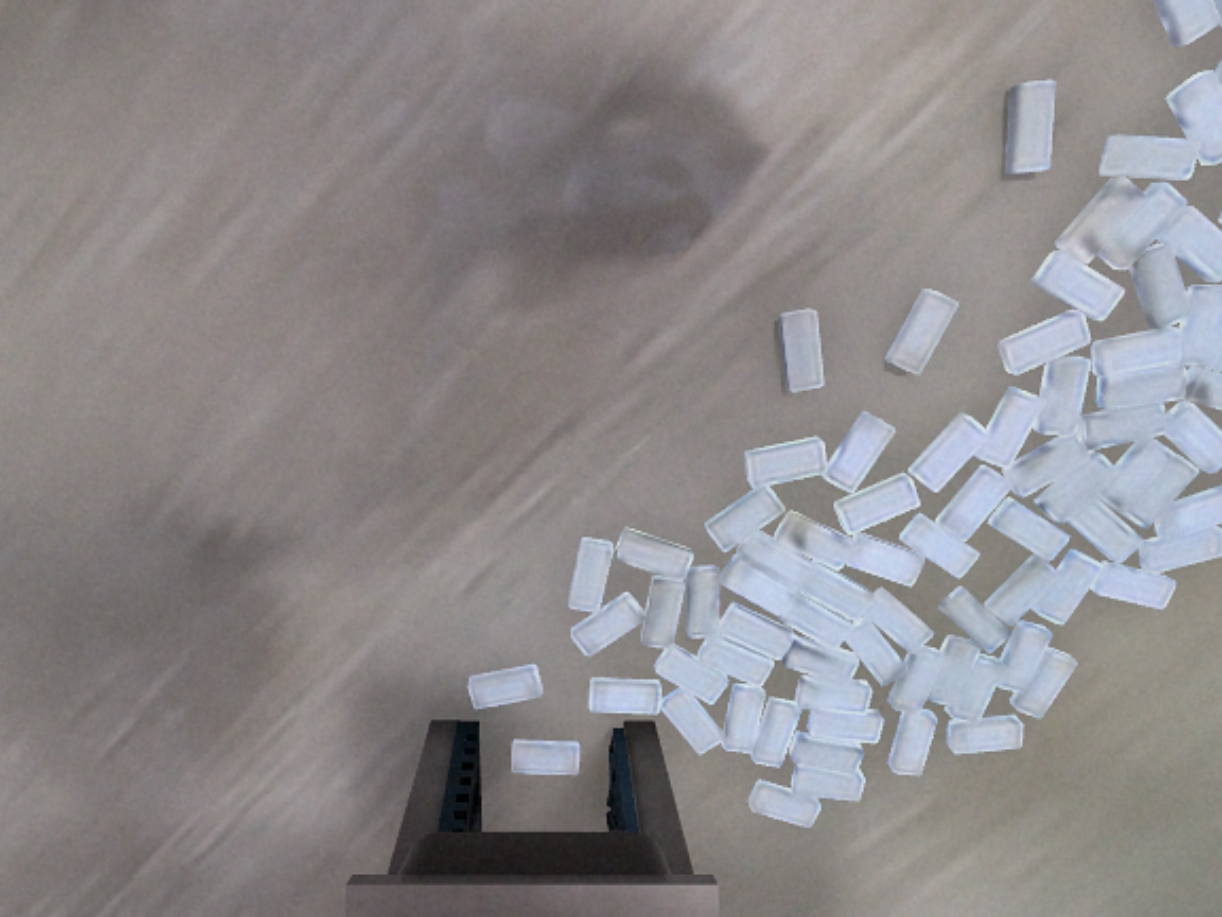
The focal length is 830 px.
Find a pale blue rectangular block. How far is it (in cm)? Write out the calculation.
Position in the image: (1053, 659)
Endpoints: (1022, 713), (1063, 651)
Span in pixels = sqrt((1063 - 1022)^2 + (713 - 651)^2) = 74 px
True span ≈ 1.3 cm
Depth = focal length * true span / span in pixels = 830 * 1.3 / 74 = 14.6 cm
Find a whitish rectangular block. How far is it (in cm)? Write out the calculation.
Position in the image: (567, 763)
Endpoints: (511, 756), (578, 758)
Span in pixels = sqrt((578 - 511)^2 + (758 - 756)^2) = 67 px
True span ≈ 1.2 cm
Depth = focal length * true span / span in pixels = 830 * 1.2 / 67 = 14.9 cm
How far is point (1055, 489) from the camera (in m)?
0.138
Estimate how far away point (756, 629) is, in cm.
14.4
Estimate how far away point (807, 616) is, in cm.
14.3
